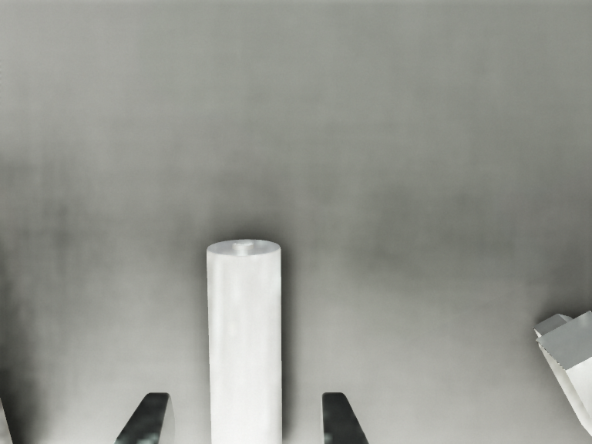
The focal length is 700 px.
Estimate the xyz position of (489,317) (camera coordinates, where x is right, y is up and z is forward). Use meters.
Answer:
(0.041, -0.020, 0.149)

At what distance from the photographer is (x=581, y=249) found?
14.6cm

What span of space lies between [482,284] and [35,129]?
97 mm

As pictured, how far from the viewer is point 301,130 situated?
142 millimetres

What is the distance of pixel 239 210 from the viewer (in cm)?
14.5

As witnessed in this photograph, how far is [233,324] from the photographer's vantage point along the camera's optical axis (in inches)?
5.28

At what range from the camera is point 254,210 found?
0.475ft

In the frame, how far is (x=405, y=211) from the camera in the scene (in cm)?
14.5

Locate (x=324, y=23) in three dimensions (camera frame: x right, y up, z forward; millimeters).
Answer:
(6, 39, 138)

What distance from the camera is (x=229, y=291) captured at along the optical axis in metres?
0.133

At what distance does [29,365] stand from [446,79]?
10.6 centimetres

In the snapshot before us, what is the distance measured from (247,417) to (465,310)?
0.166ft

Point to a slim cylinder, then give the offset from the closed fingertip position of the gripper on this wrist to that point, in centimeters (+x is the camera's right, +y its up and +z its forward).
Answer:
(230, 335), offset (-0.4, 1.2, 0.7)

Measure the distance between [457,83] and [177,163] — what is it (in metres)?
0.059

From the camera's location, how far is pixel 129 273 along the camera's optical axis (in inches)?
5.80
